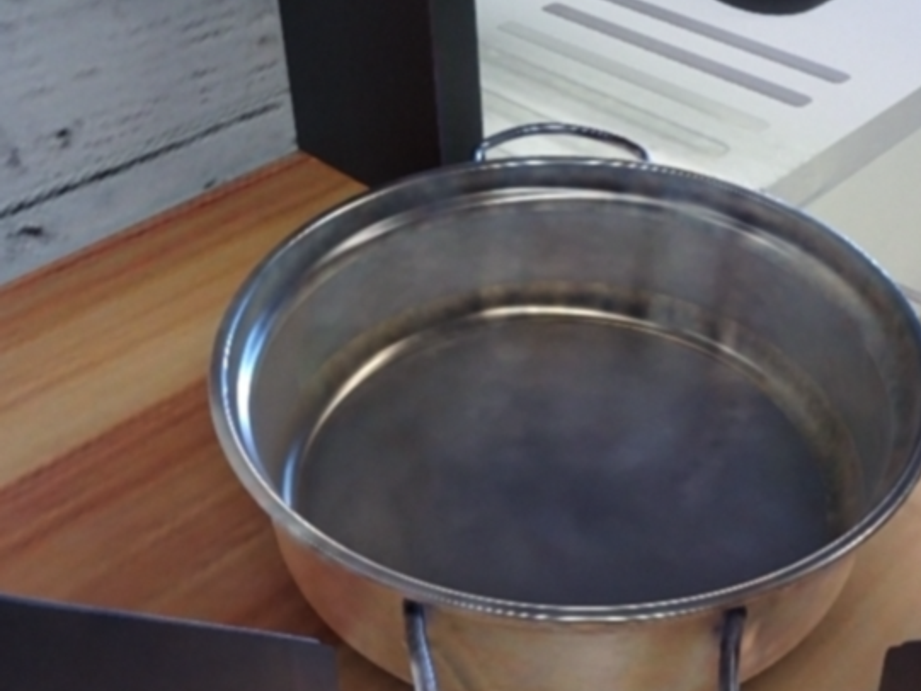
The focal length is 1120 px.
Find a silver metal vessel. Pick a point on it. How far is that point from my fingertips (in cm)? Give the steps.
Where the fingertips would meet: pixel (608, 687), depth ≈ 10.4 cm
Silver metal vessel: pixel (596, 491), depth ≈ 16.8 cm
Ahead = object depth - fingertip depth = 16.8 - 10.4 = 6.4 cm
Right of the fingertips ≈ 0.2 cm
Down from the fingertips ≈ -1.4 cm
Straight-line distance = √(ahead² + right² + down²) = √(6.4² + 0.2² + (-1.4)²) = 6.6 cm
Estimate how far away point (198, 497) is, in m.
0.167
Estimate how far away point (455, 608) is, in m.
0.116
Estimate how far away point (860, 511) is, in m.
0.161
